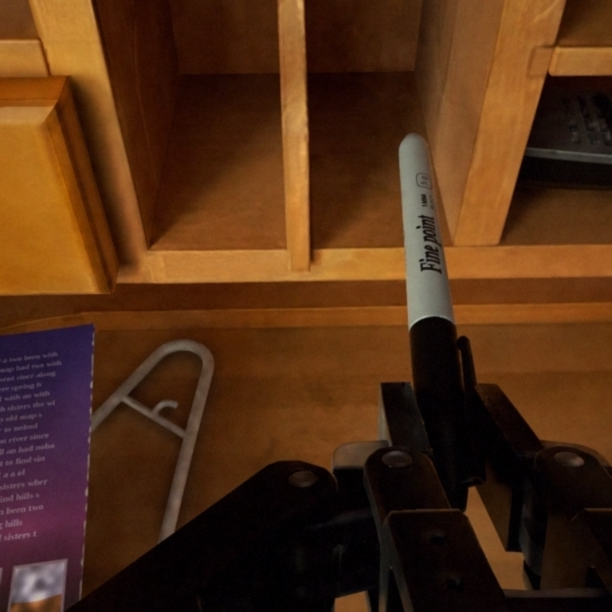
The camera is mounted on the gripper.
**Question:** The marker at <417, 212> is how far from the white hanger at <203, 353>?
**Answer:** 255 millimeters

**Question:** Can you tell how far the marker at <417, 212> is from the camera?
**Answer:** 207 millimeters

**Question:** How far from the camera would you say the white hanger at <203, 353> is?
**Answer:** 436 millimeters

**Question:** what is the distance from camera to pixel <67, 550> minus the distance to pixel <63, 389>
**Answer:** -45 millimeters

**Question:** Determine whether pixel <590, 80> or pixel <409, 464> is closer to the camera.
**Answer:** Pixel <409, 464>

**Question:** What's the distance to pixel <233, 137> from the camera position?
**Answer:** 328 millimeters

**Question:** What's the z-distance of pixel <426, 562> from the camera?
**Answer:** 88 millimeters

